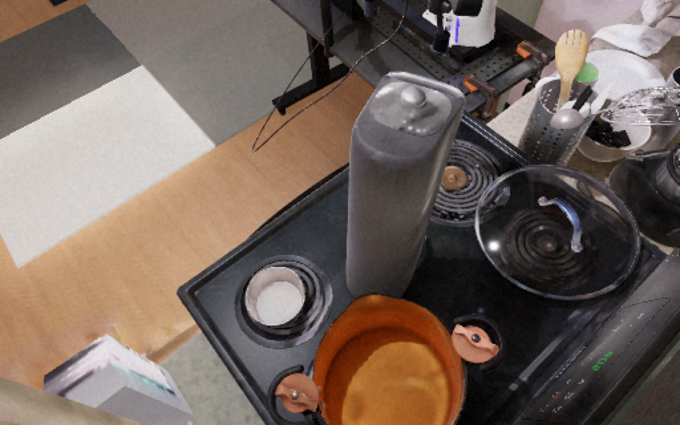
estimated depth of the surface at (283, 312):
0.849 meters.
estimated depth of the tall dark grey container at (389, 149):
0.534 meters.
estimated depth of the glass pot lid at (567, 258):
0.837 meters.
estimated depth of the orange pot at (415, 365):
0.783 meters.
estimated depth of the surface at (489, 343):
0.646 meters.
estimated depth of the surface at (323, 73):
2.292 meters.
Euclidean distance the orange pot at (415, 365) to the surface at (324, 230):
0.324 meters.
